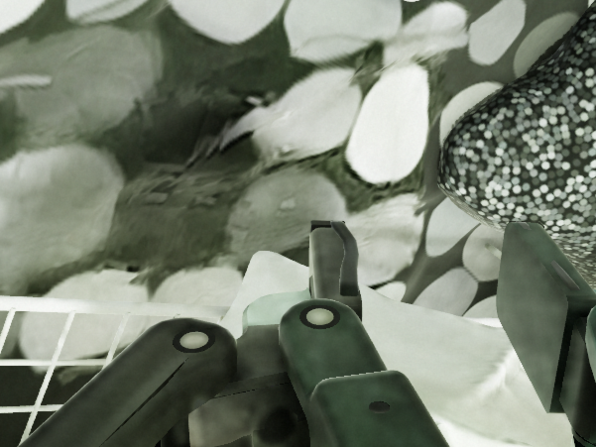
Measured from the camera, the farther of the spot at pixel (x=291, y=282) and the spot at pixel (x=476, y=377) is the spot at pixel (x=291, y=282).
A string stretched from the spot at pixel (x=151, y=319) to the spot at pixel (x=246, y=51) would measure 21.2 centimetres.
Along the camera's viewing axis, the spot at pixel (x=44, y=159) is 48.3 centimetres out.
